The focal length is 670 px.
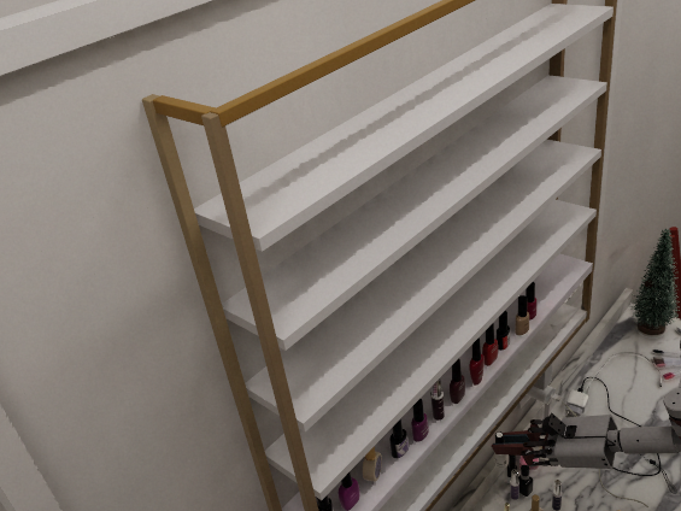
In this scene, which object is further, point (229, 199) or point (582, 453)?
point (582, 453)

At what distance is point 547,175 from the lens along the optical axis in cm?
120.4

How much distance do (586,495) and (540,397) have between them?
0.237 m

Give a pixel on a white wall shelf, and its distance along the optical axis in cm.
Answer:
[445,228], 110.4 cm

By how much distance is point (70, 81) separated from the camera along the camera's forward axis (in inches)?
22.71

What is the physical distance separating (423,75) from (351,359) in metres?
0.419

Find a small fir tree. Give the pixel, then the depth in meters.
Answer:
[657, 289], 1.850 meters

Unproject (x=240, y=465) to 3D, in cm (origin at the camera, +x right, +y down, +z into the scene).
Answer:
(-13.5, 28.4, 90.3)

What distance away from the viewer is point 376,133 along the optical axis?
0.818 m

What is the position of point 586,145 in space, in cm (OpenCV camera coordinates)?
(54.5, -24.5, 148.8)

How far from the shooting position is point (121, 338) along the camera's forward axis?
0.695m

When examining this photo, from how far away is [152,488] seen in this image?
792mm

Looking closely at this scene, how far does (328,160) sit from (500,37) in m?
0.459

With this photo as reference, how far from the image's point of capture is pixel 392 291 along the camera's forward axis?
98.2 centimetres

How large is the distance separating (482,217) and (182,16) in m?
0.637

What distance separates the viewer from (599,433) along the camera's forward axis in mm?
1081

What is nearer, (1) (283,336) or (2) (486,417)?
(1) (283,336)

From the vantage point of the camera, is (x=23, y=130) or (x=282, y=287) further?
(x=282, y=287)

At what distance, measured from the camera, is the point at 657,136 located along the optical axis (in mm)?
1850
